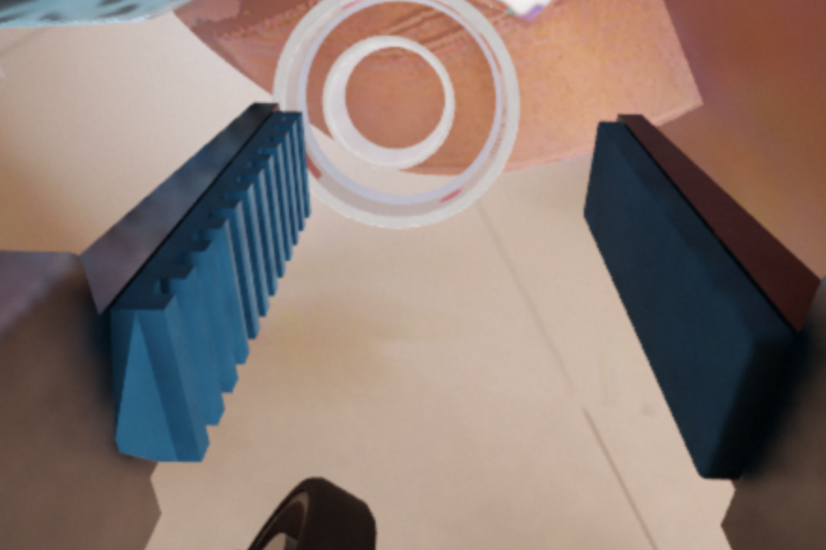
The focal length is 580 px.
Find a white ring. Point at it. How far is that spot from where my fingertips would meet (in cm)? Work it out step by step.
Where the fingertips would meet: at (447, 164), depth ≈ 8.8 cm
White ring: at (400, 160), depth ≈ 20.7 cm
Forward = object depth - fingertip depth = 20.7 - 8.8 = 11.9 cm
Right of the fingertips ≈ -1.6 cm
Down from the fingertips ≈ -1.4 cm
Total distance = √(forward² + right² + down²) = √(11.9² + (-1.6)² + (-1.4)²) = 12.1 cm
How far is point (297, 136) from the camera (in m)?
0.082
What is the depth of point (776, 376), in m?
0.043
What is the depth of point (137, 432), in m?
0.045
